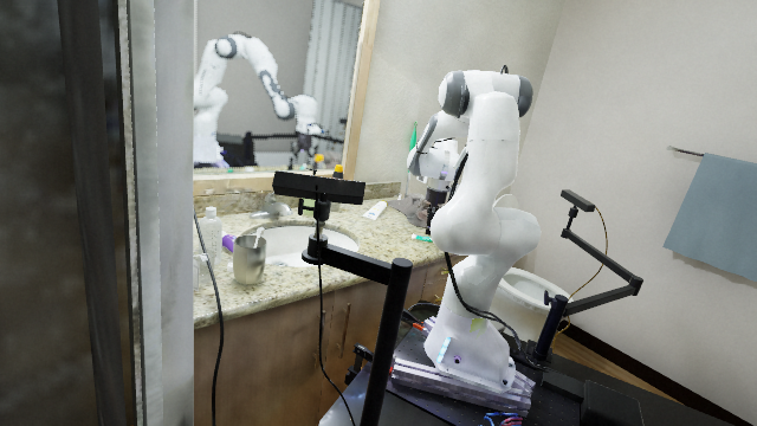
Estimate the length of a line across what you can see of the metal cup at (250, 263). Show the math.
Real size ≈ 13.1 cm
Edge pixels: (250, 234), (250, 283)
Size in pixels = 283 - 234 = 49 px
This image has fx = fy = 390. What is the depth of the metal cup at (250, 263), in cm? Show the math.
Depth = focal length · real size / size in pixels = 390 · 13.1 / 49 = 104.3 cm
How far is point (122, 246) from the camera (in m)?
1.251
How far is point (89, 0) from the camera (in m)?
0.605
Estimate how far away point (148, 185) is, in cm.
64.4
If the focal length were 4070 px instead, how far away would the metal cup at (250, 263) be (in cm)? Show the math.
Depth = focal length · real size / size in pixels = 4070 · 13.1 / 49 = 1088.1 cm
